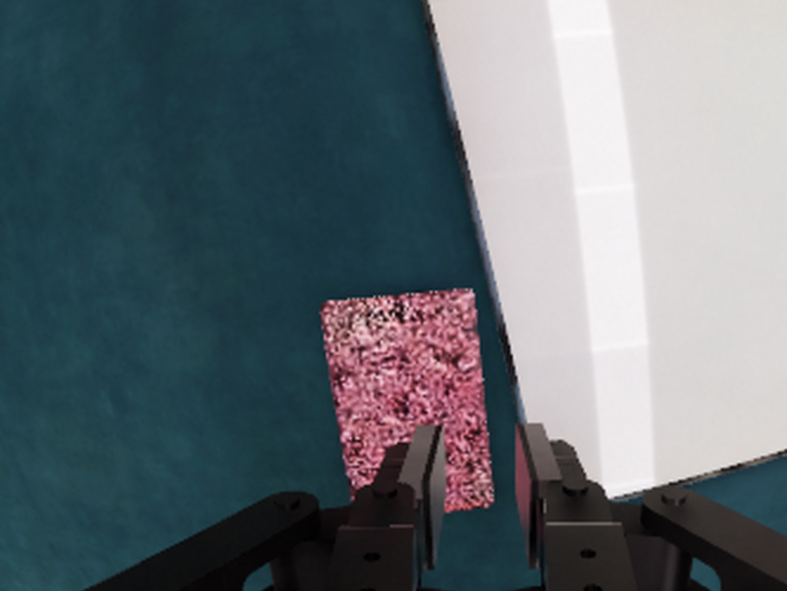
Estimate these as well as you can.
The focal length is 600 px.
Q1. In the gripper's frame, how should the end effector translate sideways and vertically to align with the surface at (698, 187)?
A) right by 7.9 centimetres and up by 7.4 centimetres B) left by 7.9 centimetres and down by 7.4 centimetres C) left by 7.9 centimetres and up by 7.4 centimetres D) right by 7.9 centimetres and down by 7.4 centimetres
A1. A)

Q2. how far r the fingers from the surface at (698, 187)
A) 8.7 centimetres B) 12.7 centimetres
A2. B)

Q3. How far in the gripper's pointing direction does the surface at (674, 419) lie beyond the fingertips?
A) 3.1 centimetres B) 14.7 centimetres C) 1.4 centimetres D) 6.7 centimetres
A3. D)

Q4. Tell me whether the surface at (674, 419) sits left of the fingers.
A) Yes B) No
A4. B)

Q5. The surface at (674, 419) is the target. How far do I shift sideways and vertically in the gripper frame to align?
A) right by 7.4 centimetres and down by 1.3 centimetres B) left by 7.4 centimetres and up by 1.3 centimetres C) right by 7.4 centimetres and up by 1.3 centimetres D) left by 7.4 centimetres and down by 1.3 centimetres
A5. A)

